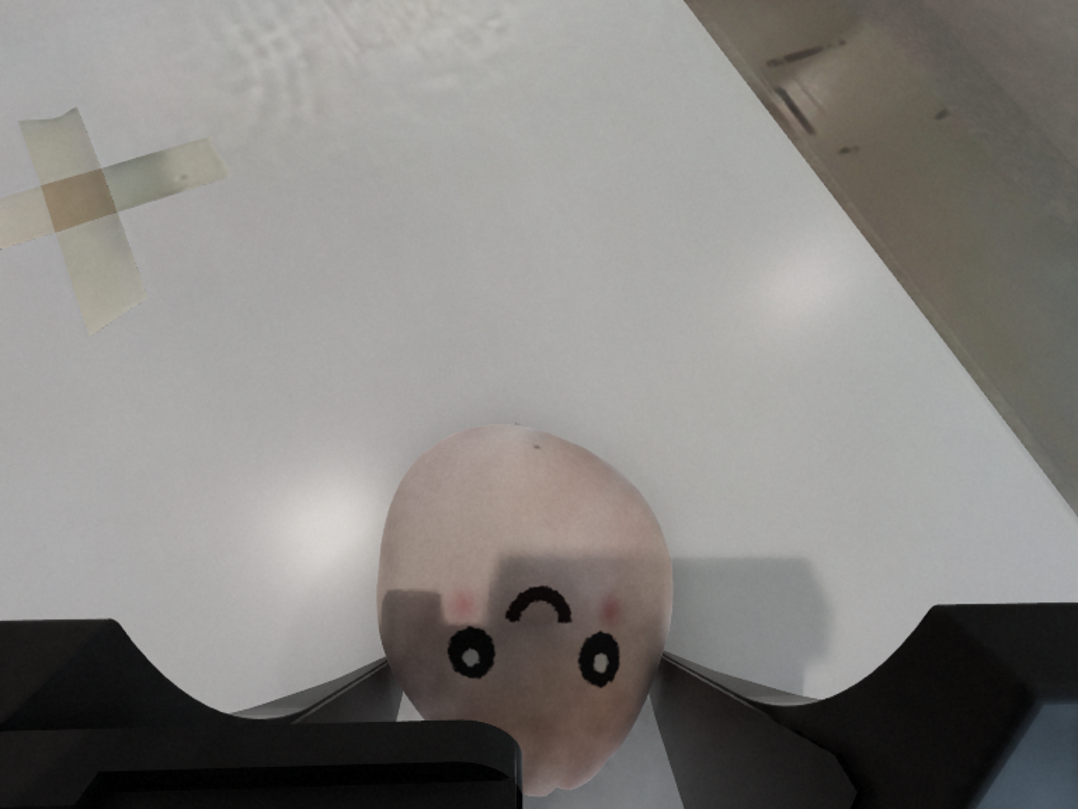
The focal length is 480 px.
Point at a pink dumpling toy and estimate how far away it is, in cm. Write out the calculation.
Position in the image: (517, 528)
Edge pixels: (393, 499), (649, 690)
Span in pixels = sqrt((649 - 393)^2 + (690 - 499)^2) = 319 px
True span: about 8.3 cm
Depth = focal length * true span / span in pixels = 480 * 8.3 / 319 = 12.5 cm
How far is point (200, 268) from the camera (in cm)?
20.6
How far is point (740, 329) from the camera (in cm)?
22.0
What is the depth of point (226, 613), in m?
0.170
